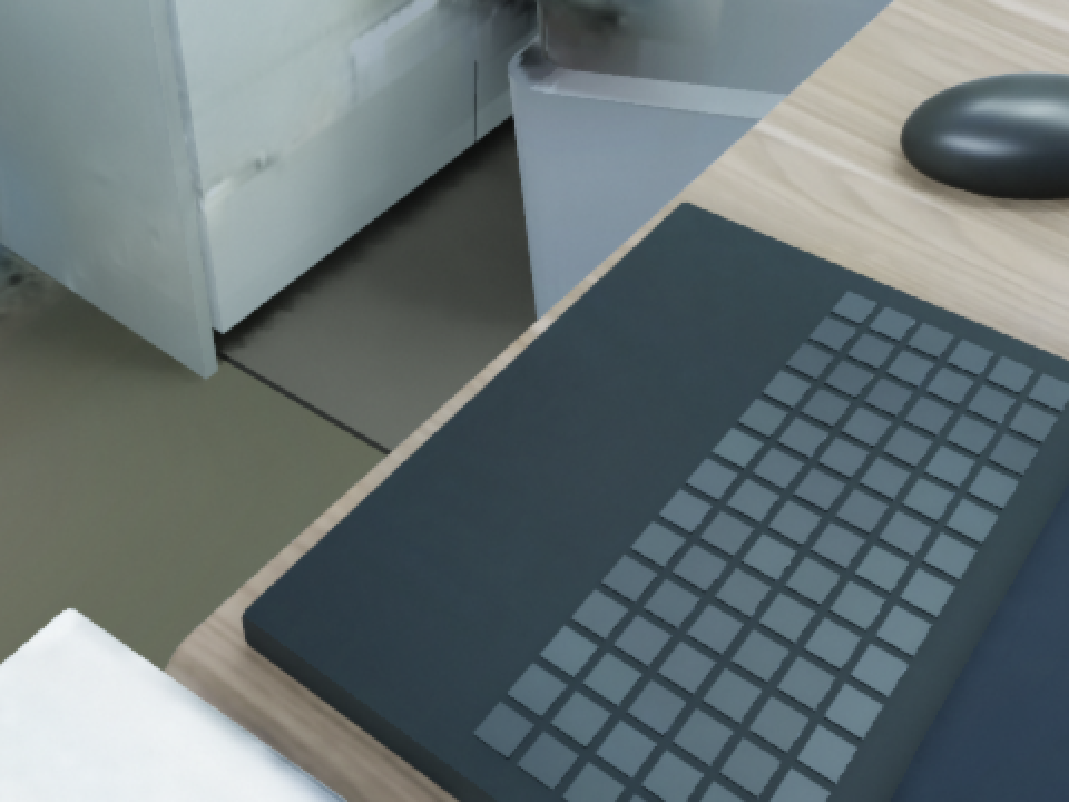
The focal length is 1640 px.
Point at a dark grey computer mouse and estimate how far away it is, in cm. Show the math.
Location: (1036, 145)
Edge pixels: (1025, 71), (1025, 199)
Apparent span = 199 − 71 = 128 px
Real span ≈ 6.3 cm
Distance from the camera = focal length × real span / apparent span = 1640 × 6.3 / 128 = 80.7 cm
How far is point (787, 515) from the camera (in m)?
0.606
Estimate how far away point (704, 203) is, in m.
0.762
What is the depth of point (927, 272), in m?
0.727
